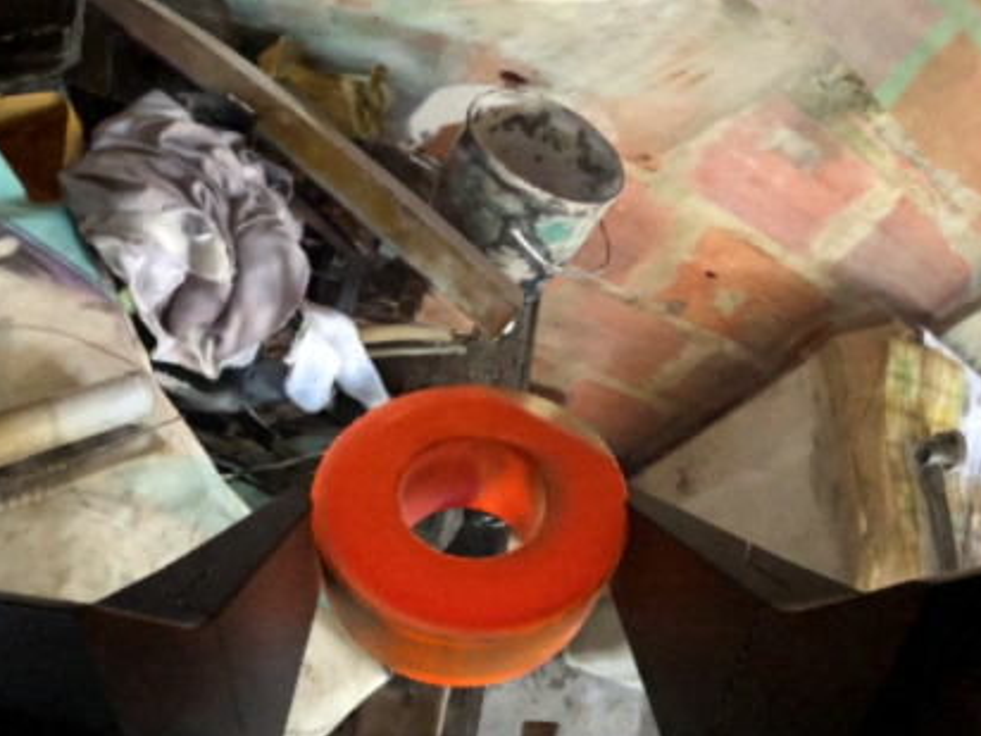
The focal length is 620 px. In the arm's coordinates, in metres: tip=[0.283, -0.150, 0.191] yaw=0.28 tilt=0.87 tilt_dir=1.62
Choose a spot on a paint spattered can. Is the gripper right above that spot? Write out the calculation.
Paint spattered can: at (501, 167)
Where the gripper would land: (310, 635)
Offset right in the image ≈ 0.123 m
Offset up in the image ≈ 0.362 m
Image right, in the arm's axes = (cos(yaw), sin(yaw)) = (cos(0.28), sin(0.28)) = (0.961, 0.276)
Image up, in the arm's axes = (-sin(yaw), cos(yaw)) = (-0.276, 0.961)
Move = offset right * image right + offset up * image up = 0.123 * (0.961, 0.276) + 0.362 * (-0.276, 0.961) = (0.018, 0.382) m
Target = tip + move = (0.283, -0.150) + (0.018, 0.382) = (0.301, 0.232) m
Distance to move = sqrt(0.018^2 + 0.382^2) = 0.382 m
Lined up (within 0.02 m)? 0.382 >= 0.02, so no
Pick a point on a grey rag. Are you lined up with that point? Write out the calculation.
Grey rag: at (191, 156)
Where the gripper would land: (310, 635)
Offset right in the image ≈ -0.116 m
Offset up in the image ≈ 0.308 m
Image right, in the arm's axes = (cos(yaw), sin(yaw)) = (cos(0.28), sin(0.28)) = (0.961, 0.276)
Image up, in the arm's axes = (-sin(yaw), cos(yaw)) = (-0.276, 0.961)
Move = offset right * image right + offset up * image up = -0.116 * (0.961, 0.276) + 0.308 * (-0.276, 0.961) = (-0.196, 0.264) m
Target = tip + move = (0.283, -0.150) + (-0.196, 0.264) = (0.087, 0.114) m
Distance to move = sqrt((-0.196)^2 + 0.264^2) = 0.329 m
Lined up (within 0.02 m)? 0.329 >= 0.02, so no
